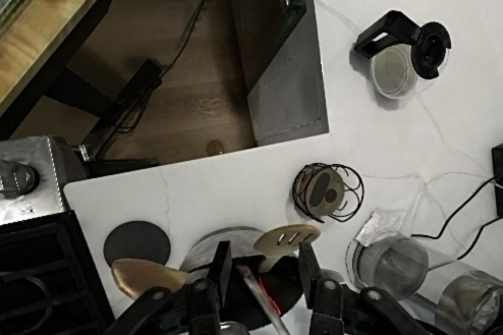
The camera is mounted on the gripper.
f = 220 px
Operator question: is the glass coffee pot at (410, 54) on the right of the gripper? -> yes
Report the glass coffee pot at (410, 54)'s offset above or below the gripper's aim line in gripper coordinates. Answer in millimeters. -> 181 mm up
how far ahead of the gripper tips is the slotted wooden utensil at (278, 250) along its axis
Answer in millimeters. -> approx. 85 mm
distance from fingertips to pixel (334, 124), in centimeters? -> approx. 40.0 cm
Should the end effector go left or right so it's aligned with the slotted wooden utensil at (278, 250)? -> right
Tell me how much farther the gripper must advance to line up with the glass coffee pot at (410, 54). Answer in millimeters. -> approx. 315 mm
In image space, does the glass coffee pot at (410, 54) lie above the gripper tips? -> yes
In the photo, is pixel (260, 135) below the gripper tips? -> no
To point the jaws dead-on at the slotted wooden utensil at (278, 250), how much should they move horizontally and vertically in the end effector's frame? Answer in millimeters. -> 17 mm right; 59 mm down
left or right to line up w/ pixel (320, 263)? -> right
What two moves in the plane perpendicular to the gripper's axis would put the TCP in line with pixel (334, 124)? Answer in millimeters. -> 152 mm right; 63 mm up
